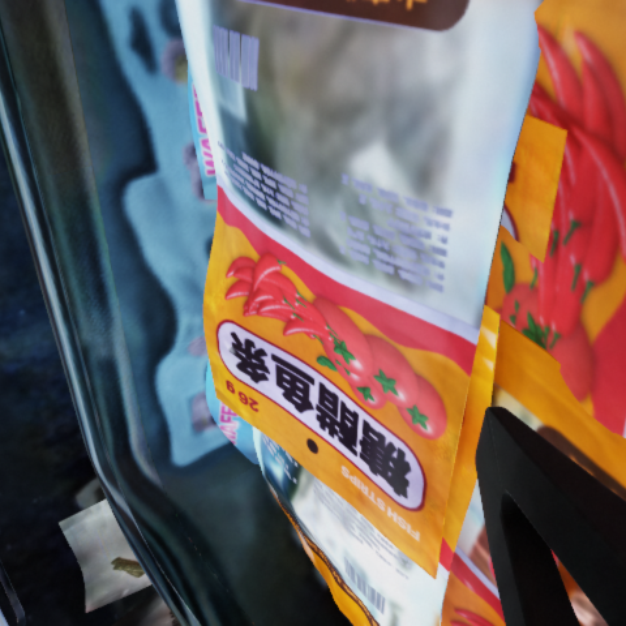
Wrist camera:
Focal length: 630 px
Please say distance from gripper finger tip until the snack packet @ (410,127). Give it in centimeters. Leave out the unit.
8.6
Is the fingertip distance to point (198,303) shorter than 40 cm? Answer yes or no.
yes
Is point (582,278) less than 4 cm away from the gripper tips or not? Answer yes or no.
no
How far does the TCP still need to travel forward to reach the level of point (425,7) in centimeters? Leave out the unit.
7.0
